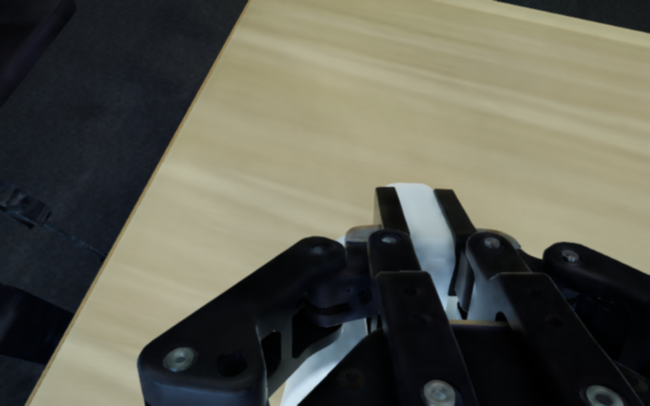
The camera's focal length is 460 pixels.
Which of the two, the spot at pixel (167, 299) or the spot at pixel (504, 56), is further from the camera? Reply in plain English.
The spot at pixel (504, 56), I'd say.
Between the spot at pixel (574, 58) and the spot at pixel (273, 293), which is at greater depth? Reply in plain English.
The spot at pixel (574, 58) is the farther one.
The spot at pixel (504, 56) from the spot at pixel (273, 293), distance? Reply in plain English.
About 0.362 meters apart.
